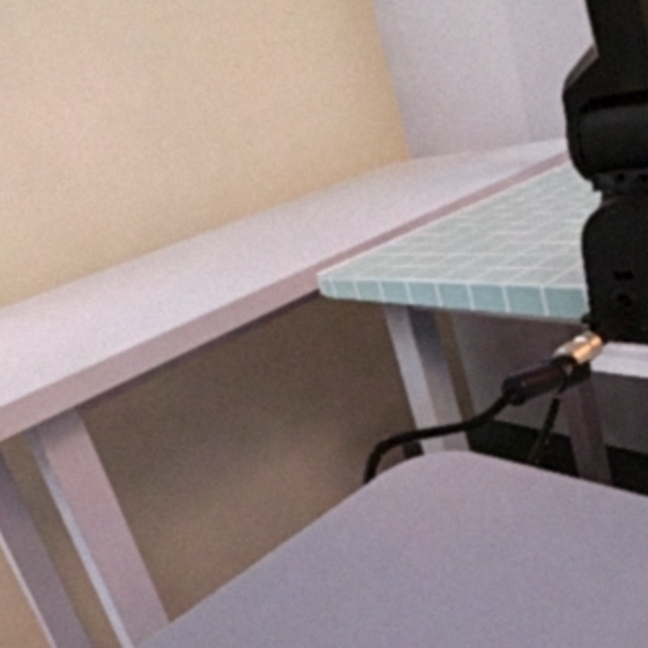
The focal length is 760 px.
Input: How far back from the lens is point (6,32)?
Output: roughly 1.4 meters
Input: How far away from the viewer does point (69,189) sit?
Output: roughly 1.4 meters
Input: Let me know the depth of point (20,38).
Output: roughly 1.4 meters
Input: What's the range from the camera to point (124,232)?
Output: roughly 1.5 meters
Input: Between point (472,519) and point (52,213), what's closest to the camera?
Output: point (472,519)
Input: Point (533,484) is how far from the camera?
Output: roughly 0.3 meters
